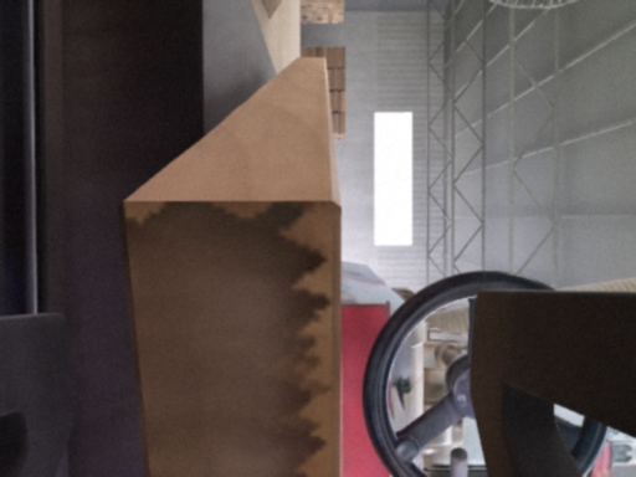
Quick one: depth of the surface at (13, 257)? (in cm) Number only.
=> 20.2
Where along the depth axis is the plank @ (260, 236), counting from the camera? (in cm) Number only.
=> 6.8
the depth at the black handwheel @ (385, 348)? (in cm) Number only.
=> 61.3
